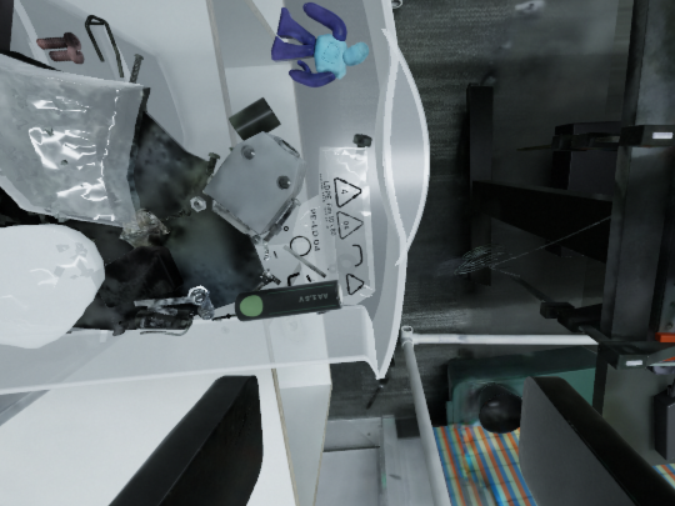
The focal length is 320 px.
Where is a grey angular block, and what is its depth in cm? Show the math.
Location: (264, 169)
Edges: (229, 222), (289, 144)
Size in the image = sqrt((289 - 229)**2 + (222 - 144)**2) = 98 px
Physical size ~ 4.1 cm
Distance from the camera = focal length * physical size / size in the image = 320 * 4.1 / 98 = 13.4 cm
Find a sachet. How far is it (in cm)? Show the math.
Location: (331, 236)
Edges: (327, 147), (335, 279)
Size in the image = sqrt((335 - 327)**2 + (279 - 147)**2) = 132 px
Physical size ~ 6.1 cm
Distance from the camera = focal length * physical size / size in the image = 320 * 6.1 / 132 = 14.8 cm
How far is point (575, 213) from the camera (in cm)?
51.8
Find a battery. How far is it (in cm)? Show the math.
Location: (313, 299)
Edges: (235, 308), (342, 293)
Size in the image = sqrt((342 - 235)**2 + (308 - 293)**2) = 108 px
Physical size ~ 5.0 cm
Distance from the camera = focal length * physical size / size in the image = 320 * 5.0 / 108 = 14.8 cm
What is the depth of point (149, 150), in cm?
13.8
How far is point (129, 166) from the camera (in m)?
0.137
